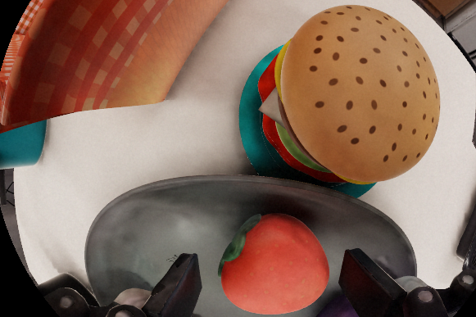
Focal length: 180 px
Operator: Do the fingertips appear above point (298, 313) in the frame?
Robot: Yes.
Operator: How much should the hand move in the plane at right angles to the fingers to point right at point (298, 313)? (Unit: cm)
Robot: Right 2.5cm; down 7.2cm.
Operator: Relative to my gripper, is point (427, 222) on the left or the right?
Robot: Right.
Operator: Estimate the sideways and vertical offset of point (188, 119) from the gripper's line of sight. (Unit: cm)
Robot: Left 4.9cm; up 7.3cm.
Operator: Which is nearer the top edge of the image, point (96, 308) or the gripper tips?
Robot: The gripper tips.
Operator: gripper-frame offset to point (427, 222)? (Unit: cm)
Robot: Right 14.2cm; down 1.2cm; forward 2.8cm.
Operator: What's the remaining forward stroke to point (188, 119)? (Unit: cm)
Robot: 3.4cm.
